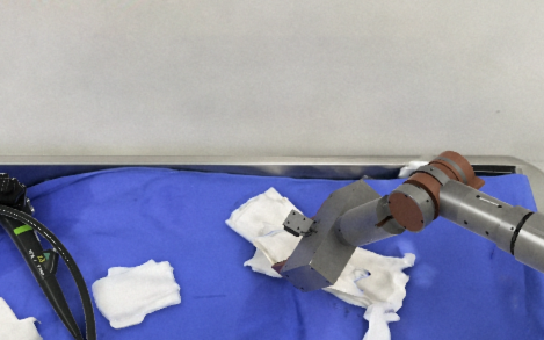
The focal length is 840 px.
Operator: From where this photo was taken, how far away is the folded white gauze cloth at (115, 291)? Round it.
Robot: 1.2 m
Operator: Between point (441, 208) and point (261, 262), which is further from where the shot was taken?
Robot: Point (261, 262)
Operator: what depth is point (57, 247) at
Round it.
Robot: 1.2 m
Operator: Please report the distance between the lens and point (318, 258). Round it.
Robot: 1.0 m
Operator: what is distance of point (277, 245) to the camera
Round it.
Robot: 1.2 m
Operator: Could you estimate how far point (36, 222) is from the camera? Round it.
Robot: 1.2 m
Operator: Give the depth of point (48, 276) relative to the camera. Round it.
Robot: 1.2 m
